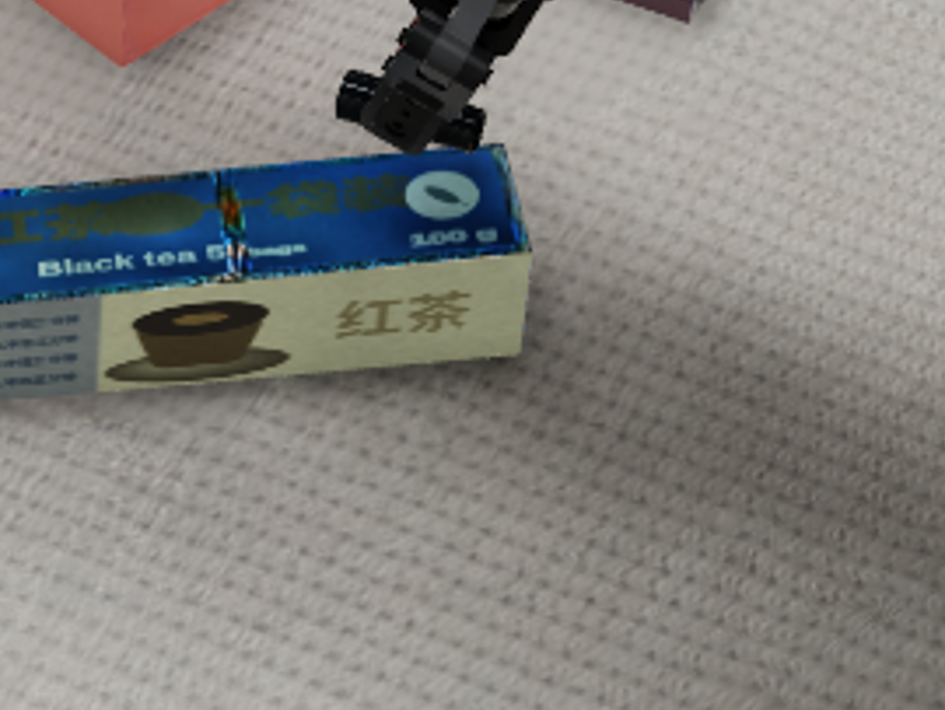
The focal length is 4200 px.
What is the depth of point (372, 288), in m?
1.319
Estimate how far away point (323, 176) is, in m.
1.336
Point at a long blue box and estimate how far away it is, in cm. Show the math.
Position in the image: (187, 309)
Edges: (187, 172), (206, 381)
Apparent span = sqrt((206 - 187)^2 + (381 - 172)^2) = 210 px
Physical span: about 6.7 cm
Distance = focal length * physical span / apparent span = 4200 * 6.7 / 210 = 134.0 cm
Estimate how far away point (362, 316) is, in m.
1.329
